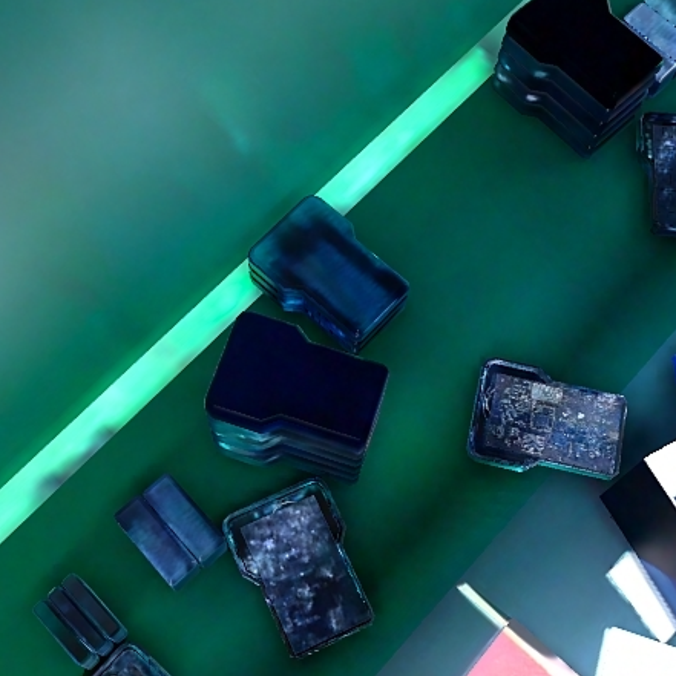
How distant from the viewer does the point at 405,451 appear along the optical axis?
1053 mm

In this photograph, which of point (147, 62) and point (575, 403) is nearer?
point (575, 403)

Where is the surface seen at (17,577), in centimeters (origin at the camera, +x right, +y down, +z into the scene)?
(-29.8, 22.2, 99.4)

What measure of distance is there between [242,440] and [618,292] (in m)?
0.434

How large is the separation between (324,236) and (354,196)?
104 millimetres

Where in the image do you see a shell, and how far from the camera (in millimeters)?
[566,16], 1104 millimeters

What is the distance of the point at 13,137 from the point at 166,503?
46.1 cm

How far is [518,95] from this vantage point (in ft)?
3.860

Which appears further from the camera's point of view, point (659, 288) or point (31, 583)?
point (659, 288)

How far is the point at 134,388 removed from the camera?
1065 millimetres

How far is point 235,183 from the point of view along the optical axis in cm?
115.5

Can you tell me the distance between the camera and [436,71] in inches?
47.93

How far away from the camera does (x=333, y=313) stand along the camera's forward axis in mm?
1042

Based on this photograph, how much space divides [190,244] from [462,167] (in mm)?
307

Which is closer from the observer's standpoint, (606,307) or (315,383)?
(315,383)

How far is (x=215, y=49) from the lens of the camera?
1217 mm

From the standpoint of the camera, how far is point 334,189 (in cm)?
115.7

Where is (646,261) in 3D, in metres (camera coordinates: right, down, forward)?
(0.326, -0.081, 1.140)
